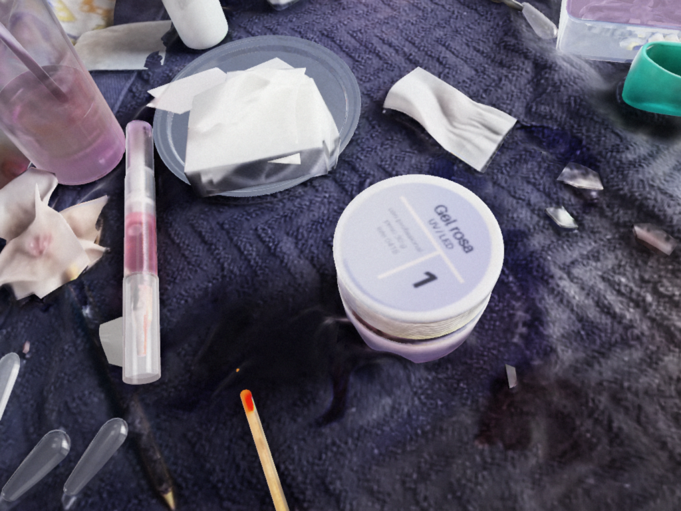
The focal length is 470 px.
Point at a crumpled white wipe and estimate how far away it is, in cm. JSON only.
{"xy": [469, 129], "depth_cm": 21.4}
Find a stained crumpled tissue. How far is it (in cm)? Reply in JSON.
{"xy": [68, 239], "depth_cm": 18.8}
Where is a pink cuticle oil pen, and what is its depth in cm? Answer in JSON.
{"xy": [145, 221], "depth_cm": 19.5}
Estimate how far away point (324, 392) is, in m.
0.17
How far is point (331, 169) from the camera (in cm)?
21.1
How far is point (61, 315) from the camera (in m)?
0.19
